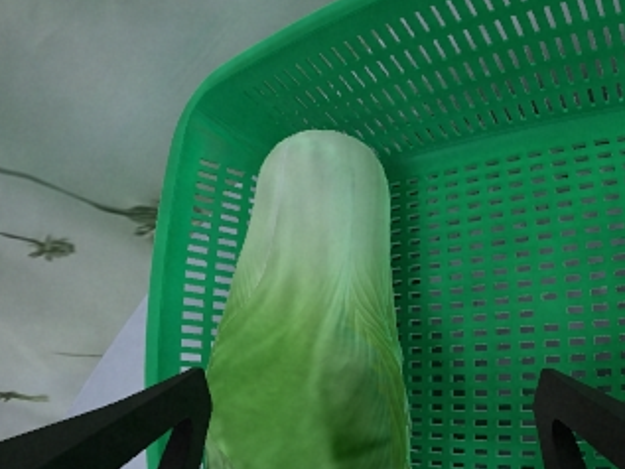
the point at (34, 341) rearward offset from the point at (517, 456):
10.2 in.
the green plastic basket at (251, 97) rearward offset from the point at (338, 294):
2.1 in.
the point at (2, 268) rearward offset from the point at (574, 215):
5.5 in.
